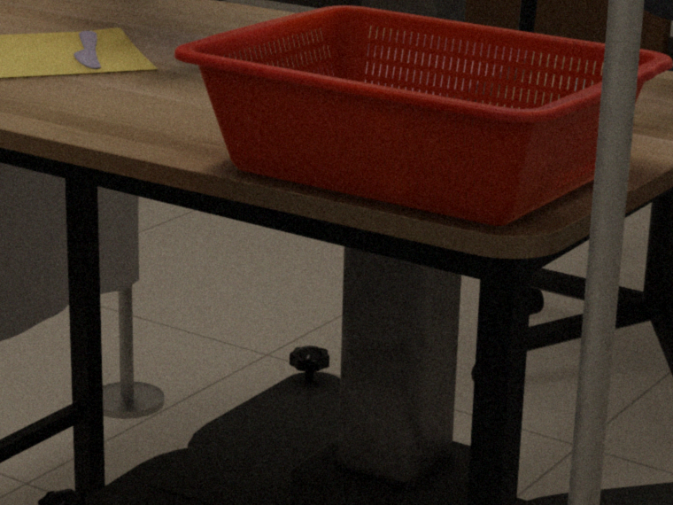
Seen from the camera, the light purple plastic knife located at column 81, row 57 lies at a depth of 1.75 m.
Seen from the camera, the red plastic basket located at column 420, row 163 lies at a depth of 1.28 m.
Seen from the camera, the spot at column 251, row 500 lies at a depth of 2.29 m.
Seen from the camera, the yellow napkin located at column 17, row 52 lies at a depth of 1.78 m.
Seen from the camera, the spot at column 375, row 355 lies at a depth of 2.14 m.
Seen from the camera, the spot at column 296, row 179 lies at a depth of 1.37 m.
